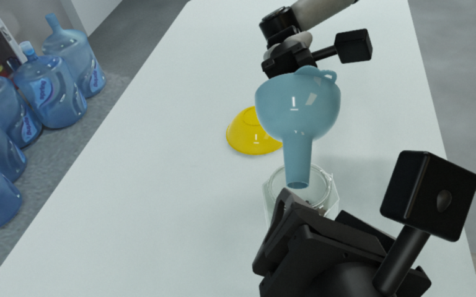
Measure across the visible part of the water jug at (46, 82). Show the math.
True size ≈ 28.5 cm
Edge pixels: (26, 97), (68, 68)
Size in pixels = √((68 - 26)² + (97 - 68)²) = 51 px
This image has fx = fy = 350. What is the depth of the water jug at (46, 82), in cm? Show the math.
Distance = focal length × true size / size in pixels = 350 × 28.5 / 51 = 195.6 cm
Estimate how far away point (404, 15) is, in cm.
109.7
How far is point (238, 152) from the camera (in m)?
0.78
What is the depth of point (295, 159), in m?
0.37
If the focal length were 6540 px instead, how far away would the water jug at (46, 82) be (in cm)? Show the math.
Distance = focal length × true size / size in pixels = 6540 × 28.5 / 51 = 3654.7 cm
